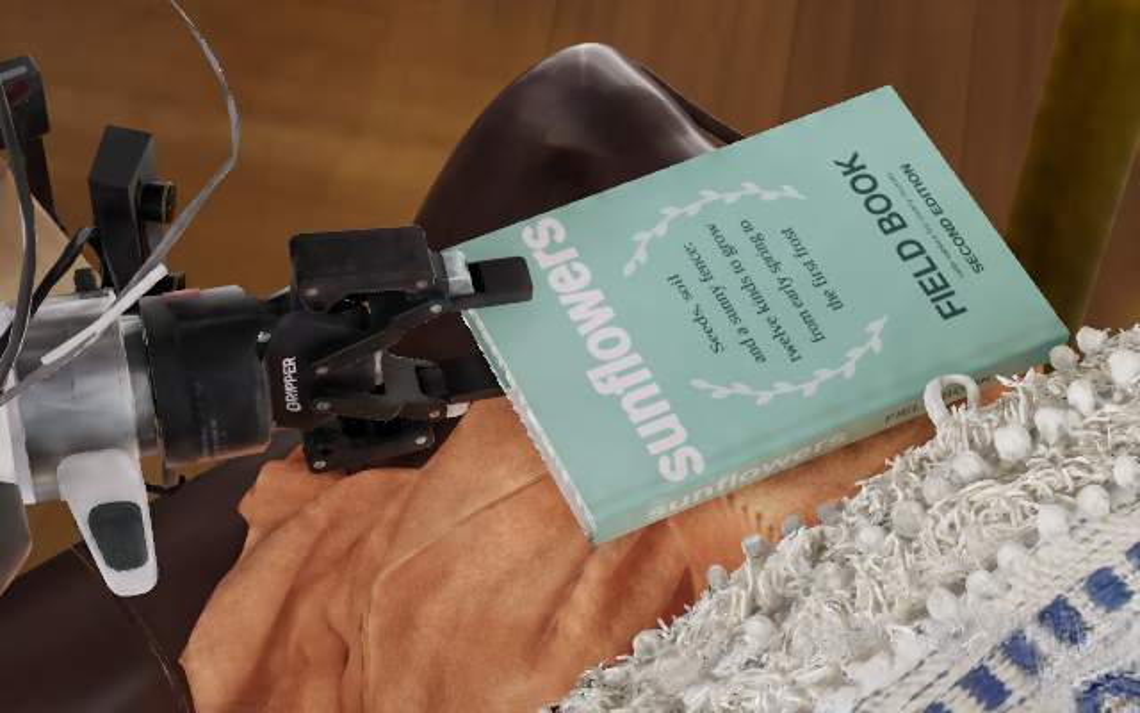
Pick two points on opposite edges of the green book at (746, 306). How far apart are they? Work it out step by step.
Physical size ≈ 24.5 cm
Edge pixels: (509, 402), (981, 211)
Apparent size = √((981 − 509)² + (402 − 211)²) = 509 px
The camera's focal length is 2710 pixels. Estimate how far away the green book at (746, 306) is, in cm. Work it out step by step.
Depth = focal length × physical size ÷ apparent size = 2710 × 24.5 ÷ 509 = 130.4 cm
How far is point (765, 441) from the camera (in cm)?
118.7
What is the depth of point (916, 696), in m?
1.060
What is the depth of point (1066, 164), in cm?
158.1
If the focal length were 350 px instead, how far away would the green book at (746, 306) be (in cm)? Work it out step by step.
Depth = focal length × physical size ÷ apparent size = 350 × 24.5 ÷ 509 = 16.8 cm
